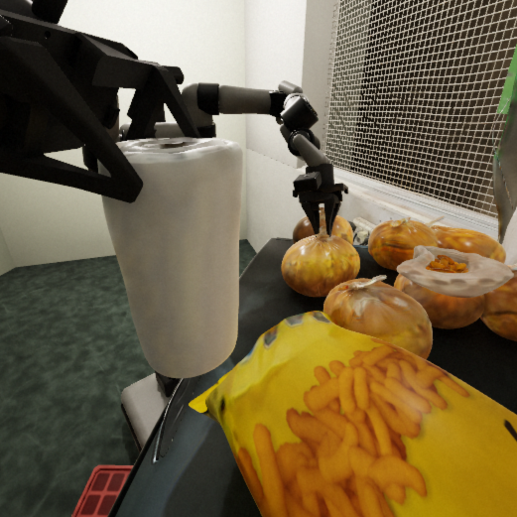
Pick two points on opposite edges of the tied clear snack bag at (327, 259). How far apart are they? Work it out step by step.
Real size ≈ 15.3 cm
Endpoints: (288, 284), (351, 244)
Size in pixels = √((351 - 288)² + (284 - 244)²) = 75 px
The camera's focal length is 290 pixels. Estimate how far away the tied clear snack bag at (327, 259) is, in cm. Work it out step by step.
Depth = focal length × real size / size in pixels = 290 × 15.3 / 75 = 59.2 cm
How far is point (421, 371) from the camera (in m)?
0.30
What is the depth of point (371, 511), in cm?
20.7
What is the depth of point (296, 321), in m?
0.35
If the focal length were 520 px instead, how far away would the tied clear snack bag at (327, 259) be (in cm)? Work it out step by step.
Depth = focal length × real size / size in pixels = 520 × 15.3 / 75 = 106.1 cm
